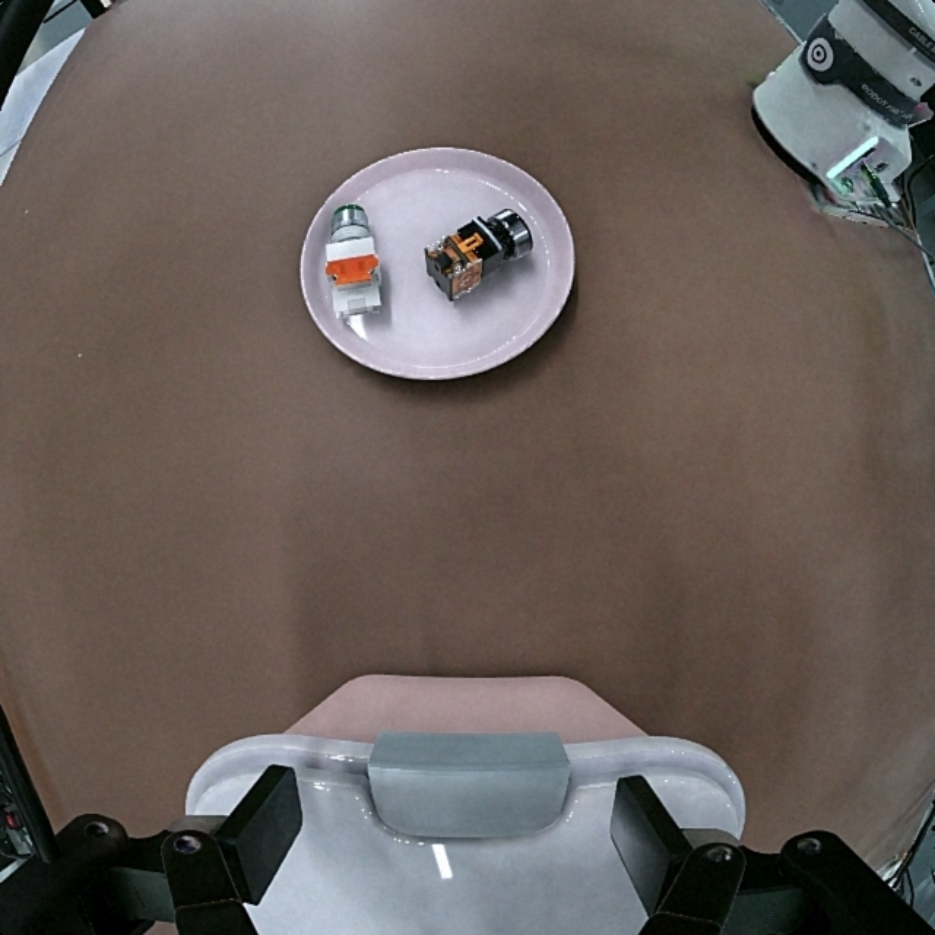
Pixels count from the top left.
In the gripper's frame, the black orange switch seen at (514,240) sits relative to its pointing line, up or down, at 0.253 meters up.
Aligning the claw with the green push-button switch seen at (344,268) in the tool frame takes 0.074 meters left and 0.234 meters up.
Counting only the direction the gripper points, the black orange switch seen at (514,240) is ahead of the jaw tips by 0.127 meters.
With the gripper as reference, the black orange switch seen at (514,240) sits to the right.
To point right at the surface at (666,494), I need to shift 0.139 meters right and 0.093 meters up.
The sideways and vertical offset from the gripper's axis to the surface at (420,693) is 0.023 meters left and 0.021 meters down.
